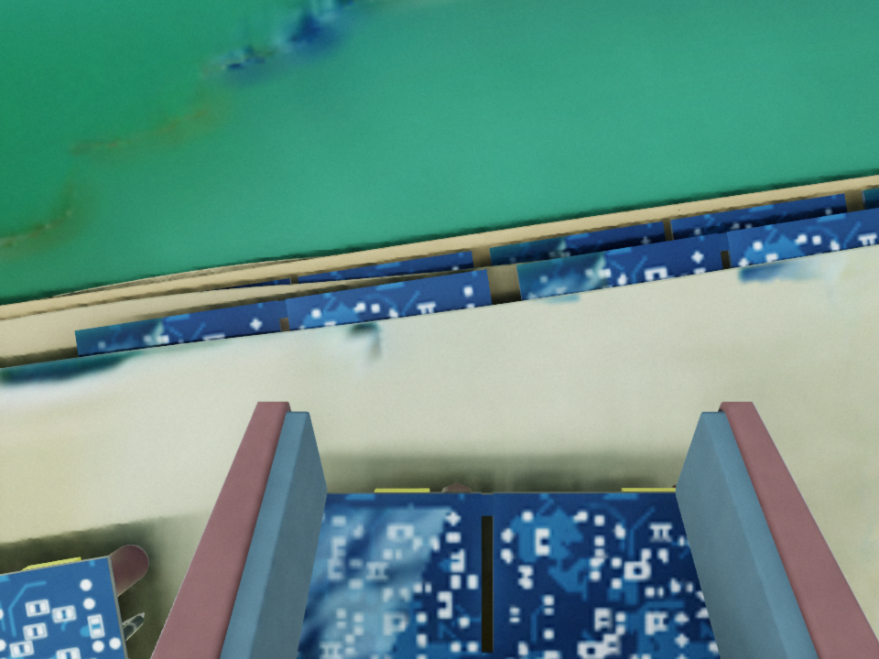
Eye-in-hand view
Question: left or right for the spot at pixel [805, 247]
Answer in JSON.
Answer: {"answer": "right"}

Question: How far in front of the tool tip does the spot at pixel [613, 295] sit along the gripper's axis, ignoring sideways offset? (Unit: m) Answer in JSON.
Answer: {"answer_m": 0.051}

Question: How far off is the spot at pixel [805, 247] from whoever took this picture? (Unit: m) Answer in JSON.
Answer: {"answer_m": 0.153}

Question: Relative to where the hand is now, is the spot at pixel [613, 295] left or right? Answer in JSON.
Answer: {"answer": "right"}

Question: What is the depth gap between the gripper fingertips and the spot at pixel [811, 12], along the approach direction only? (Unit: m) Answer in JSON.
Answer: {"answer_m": 0.195}

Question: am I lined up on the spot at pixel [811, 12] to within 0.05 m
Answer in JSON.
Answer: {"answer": false}

